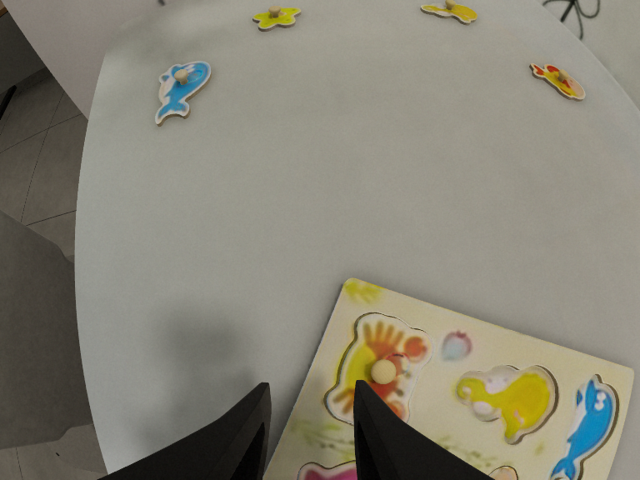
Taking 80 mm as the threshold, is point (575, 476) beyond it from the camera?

yes

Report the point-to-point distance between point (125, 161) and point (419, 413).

252 mm

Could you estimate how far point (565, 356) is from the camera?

143 mm

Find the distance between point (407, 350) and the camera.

151 mm

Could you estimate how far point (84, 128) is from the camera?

1205 mm

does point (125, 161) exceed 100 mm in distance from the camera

yes

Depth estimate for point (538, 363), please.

143 mm

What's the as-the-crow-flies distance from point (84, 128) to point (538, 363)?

1760 mm

